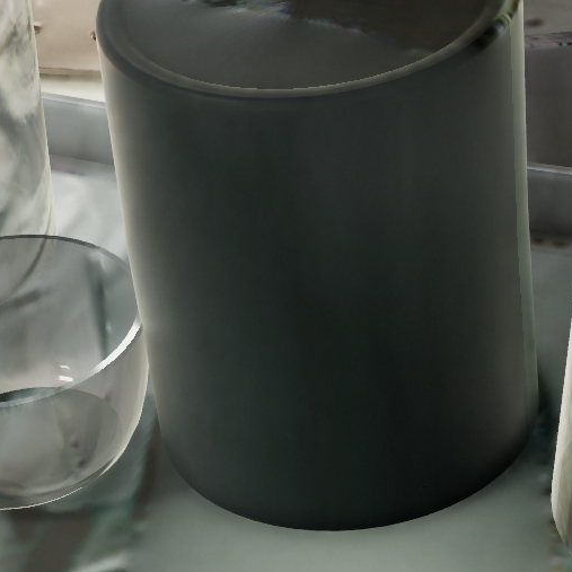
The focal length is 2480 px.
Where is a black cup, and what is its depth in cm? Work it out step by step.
Location: (397, 317)
Edges: (130, 269), (530, 253)
Size in the image = √((530 − 130)² + (269 − 253)²) = 400 px
Actual size ≈ 8.3 cm
Distance = focal length × actual size / size in the image = 2480 × 8.3 / 400 = 51.5 cm
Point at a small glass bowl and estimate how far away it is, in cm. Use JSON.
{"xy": [56, 305], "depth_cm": 58.1}
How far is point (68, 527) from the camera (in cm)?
54.2
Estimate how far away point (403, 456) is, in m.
0.518
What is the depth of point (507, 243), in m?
0.510
